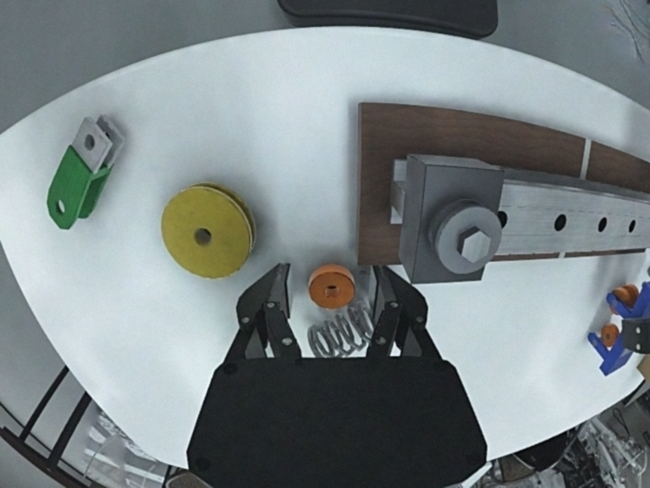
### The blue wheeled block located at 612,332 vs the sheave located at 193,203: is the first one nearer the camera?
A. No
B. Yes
A

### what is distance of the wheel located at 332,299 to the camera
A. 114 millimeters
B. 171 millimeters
B

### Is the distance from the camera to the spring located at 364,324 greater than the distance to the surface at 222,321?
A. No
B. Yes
A

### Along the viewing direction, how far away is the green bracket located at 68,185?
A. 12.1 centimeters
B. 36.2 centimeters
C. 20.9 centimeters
A

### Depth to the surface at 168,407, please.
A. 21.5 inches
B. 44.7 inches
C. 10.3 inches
C

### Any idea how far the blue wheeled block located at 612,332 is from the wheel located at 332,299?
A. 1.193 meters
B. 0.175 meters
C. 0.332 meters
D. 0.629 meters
C

